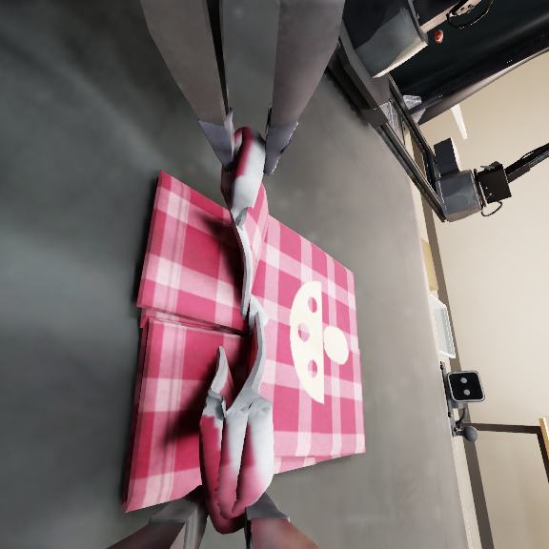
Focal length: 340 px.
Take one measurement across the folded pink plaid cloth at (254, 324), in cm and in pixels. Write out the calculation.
Real size ~ 16.5 cm
Opposite edges: (239, 529), (264, 189)
Size in the image = sqrt((264 - 239)**2 + (529 - 189)**2) = 341 px
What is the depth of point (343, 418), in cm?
26.0
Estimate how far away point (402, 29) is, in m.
0.41
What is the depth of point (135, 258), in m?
0.17
